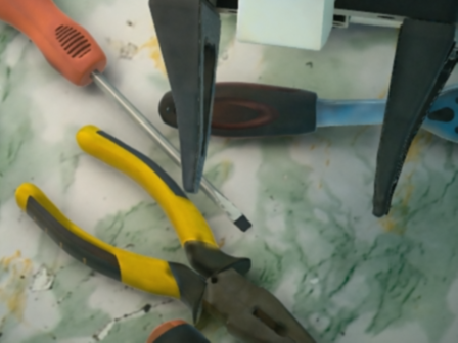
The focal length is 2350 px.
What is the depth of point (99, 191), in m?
1.01
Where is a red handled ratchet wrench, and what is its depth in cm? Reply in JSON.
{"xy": [295, 116], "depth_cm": 100.3}
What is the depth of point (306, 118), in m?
1.00
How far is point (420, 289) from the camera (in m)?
0.98
